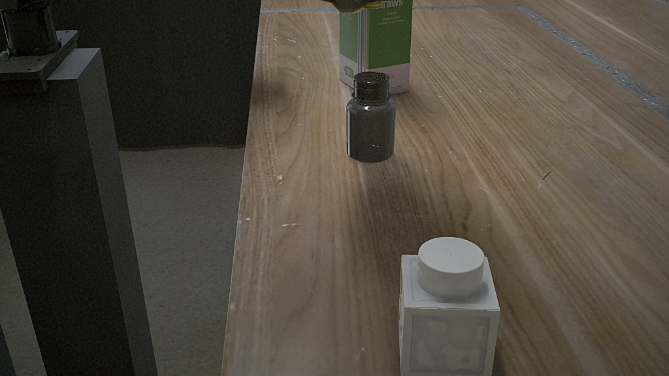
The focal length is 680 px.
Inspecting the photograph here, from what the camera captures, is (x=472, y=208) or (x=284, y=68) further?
(x=284, y=68)

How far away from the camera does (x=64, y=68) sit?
0.916m

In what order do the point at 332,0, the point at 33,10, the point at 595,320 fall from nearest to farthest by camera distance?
1. the point at 595,320
2. the point at 332,0
3. the point at 33,10

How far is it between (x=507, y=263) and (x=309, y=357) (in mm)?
174

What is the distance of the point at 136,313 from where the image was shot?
115.6 cm

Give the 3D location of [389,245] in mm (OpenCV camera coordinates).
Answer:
(42, 44, 520)

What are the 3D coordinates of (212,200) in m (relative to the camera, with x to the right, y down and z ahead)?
(-0.429, 0.043, 2.379)

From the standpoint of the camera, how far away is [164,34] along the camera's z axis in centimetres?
252.9

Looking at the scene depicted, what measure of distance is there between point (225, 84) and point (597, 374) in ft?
7.724

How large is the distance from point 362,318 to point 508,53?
62.1 centimetres

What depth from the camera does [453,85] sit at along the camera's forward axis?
84.0cm

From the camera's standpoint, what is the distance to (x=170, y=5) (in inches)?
97.75

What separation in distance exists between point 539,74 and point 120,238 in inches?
26.48

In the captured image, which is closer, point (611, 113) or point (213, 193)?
point (611, 113)

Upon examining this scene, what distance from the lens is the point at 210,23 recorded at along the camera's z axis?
252.3cm

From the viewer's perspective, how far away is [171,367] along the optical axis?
1.641 m

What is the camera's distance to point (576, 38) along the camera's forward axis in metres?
1.020
